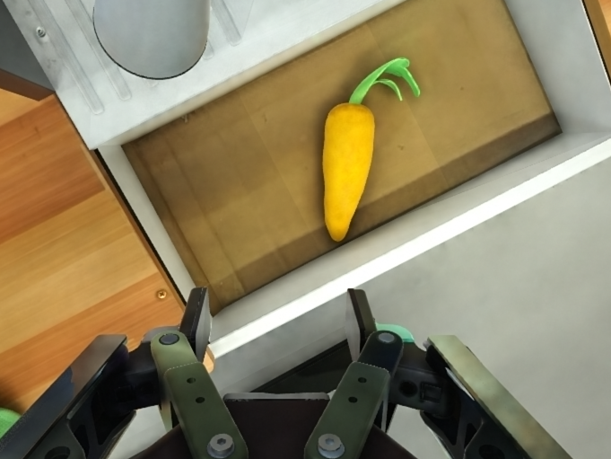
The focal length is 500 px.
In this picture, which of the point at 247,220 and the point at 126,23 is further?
the point at 247,220

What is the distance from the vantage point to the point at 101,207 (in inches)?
11.74

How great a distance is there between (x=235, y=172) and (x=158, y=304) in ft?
0.439

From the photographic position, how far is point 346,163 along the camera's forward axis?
0.369m

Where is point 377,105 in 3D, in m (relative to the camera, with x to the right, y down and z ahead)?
(0.057, -0.100, 0.403)

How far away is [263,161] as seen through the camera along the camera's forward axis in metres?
0.402

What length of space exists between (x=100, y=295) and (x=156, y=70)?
191 mm

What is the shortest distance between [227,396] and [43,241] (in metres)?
0.211

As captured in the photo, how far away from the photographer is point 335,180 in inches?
14.80

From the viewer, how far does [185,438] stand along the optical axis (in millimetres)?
125

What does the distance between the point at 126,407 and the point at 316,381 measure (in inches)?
31.48

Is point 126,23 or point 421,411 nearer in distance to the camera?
point 126,23

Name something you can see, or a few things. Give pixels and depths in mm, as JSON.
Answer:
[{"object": "toy carrot", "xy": [353, 162], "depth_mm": 369}]

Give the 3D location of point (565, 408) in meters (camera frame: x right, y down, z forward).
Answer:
(0.534, 0.368, 1.046)

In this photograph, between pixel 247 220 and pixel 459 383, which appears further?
pixel 247 220

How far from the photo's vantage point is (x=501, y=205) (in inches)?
13.75

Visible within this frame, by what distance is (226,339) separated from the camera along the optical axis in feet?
1.105

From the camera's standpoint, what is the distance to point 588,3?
331 millimetres
